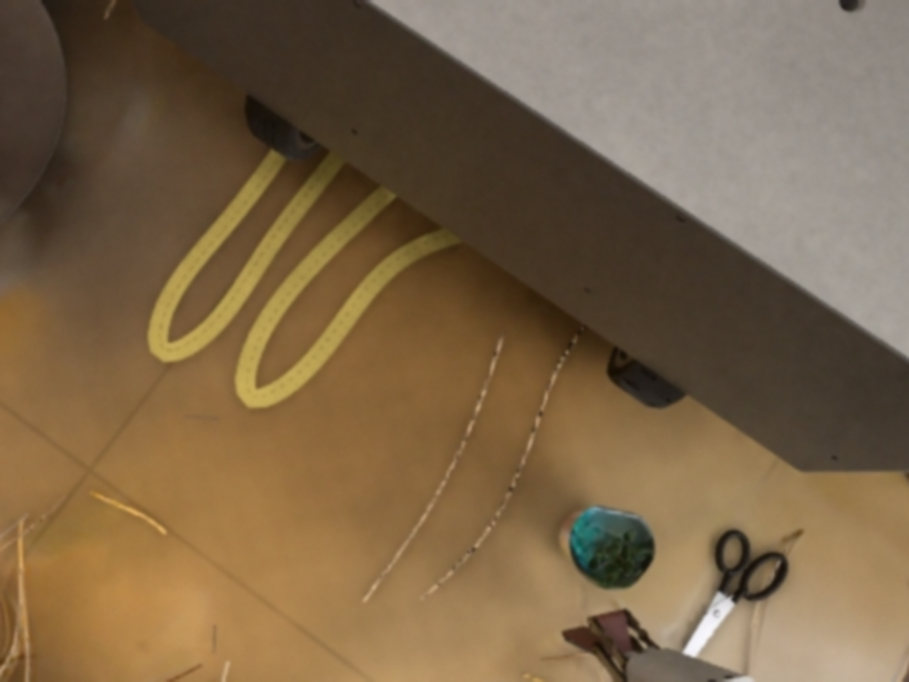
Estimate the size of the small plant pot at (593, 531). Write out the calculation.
Physical size: about 7.1 cm
Opposite edges: (577, 511), (641, 575)
Size in pixels = sqrt((641 - 577)^2 + (575 - 511)^2) = 91 px
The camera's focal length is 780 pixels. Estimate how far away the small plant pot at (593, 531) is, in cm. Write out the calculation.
Depth = focal length * physical size / size in pixels = 780 * 7.1 / 91 = 60.9 cm
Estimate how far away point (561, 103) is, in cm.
33.7
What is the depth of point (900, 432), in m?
0.377
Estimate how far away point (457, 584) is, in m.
0.686
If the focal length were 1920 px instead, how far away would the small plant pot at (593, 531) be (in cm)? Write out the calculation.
Depth = focal length * physical size / size in pixels = 1920 * 7.1 / 91 = 149.8 cm
